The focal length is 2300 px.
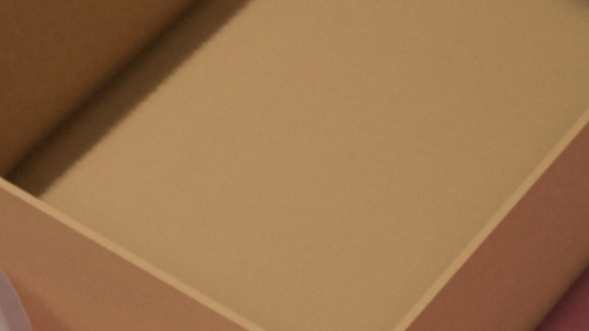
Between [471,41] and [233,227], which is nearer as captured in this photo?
[233,227]

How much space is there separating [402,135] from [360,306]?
0.055 meters

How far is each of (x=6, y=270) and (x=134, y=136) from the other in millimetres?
78

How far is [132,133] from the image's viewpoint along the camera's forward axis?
567mm

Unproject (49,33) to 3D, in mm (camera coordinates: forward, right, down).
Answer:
(544, -58, -31)

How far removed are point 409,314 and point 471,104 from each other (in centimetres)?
13.0

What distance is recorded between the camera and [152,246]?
542mm

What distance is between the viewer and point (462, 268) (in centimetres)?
46.5

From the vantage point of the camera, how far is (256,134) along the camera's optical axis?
56.7cm

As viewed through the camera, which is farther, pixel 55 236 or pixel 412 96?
pixel 412 96

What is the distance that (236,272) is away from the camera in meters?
0.537

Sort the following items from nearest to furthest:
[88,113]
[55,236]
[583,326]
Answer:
[55,236] → [583,326] → [88,113]

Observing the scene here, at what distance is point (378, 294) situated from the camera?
21.00 inches

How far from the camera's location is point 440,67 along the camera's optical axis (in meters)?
0.584

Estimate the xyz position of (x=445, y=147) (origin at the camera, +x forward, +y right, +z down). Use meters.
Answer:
(0.565, 0.037, -0.004)

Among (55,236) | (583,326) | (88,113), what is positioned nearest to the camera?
(55,236)

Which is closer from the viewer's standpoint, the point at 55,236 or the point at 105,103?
the point at 55,236

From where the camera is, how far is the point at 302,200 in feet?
1.814

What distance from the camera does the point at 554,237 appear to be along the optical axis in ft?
1.672

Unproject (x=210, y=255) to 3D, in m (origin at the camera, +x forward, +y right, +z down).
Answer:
(0.541, -0.020, 0.021)

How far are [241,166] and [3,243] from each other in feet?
0.283

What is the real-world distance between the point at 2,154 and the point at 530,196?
139 mm
